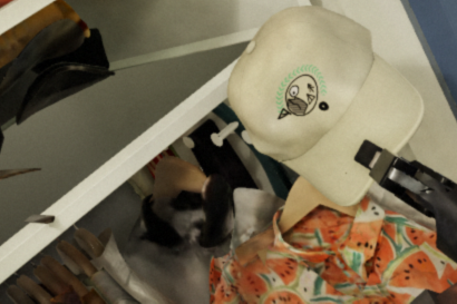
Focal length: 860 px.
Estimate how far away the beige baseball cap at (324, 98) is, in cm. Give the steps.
Physical span ≈ 15.9 cm
Endpoints: (280, 162), (371, 32)
Span in pixels = √((371 − 280)² + (162 − 32)²) = 159 px
Depth = focal length × physical span / span in pixels = 860 × 15.9 / 159 = 86.0 cm
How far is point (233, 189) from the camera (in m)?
1.289
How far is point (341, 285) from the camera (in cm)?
119.2
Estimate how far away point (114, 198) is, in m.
1.551
